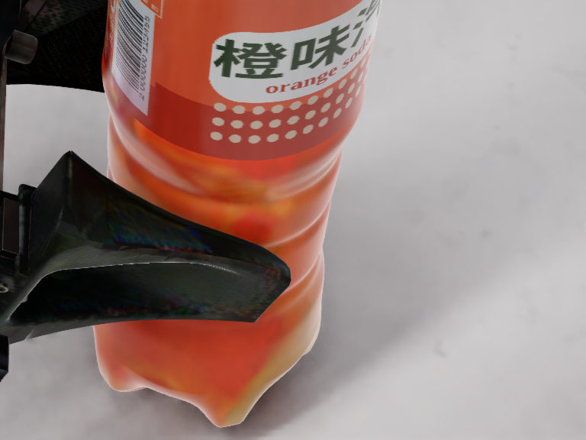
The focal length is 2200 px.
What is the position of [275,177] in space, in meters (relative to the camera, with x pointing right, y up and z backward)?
(-0.004, 0.010, -0.503)

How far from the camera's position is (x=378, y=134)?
2.205 feet

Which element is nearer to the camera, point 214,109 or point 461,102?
point 214,109

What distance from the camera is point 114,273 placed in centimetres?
51.8

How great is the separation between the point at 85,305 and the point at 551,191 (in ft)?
0.631

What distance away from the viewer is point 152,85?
48.7cm

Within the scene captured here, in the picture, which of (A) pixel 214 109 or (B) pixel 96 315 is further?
(B) pixel 96 315

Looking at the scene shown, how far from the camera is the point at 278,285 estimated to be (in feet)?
1.725

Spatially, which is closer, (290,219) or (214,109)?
(214,109)

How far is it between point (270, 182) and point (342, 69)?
0.116 feet

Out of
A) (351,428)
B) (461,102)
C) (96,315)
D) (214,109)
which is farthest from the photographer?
(461,102)

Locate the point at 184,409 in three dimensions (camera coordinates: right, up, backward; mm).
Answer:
(-30, -52, -606)

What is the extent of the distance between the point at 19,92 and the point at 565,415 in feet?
0.648

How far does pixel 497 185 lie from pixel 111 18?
20.0cm

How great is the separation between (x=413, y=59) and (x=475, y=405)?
0.431 feet

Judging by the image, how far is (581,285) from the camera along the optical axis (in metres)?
0.638

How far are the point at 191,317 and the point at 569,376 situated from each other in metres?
0.134

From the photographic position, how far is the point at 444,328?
2.056 feet

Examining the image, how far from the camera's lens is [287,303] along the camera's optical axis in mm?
557

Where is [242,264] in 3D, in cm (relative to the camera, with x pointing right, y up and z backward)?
(-1.2, -1.0, -51.6)

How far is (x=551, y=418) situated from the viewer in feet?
1.997

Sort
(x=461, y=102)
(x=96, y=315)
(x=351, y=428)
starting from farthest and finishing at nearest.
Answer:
(x=461, y=102) → (x=351, y=428) → (x=96, y=315)

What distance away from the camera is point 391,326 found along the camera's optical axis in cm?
62.6
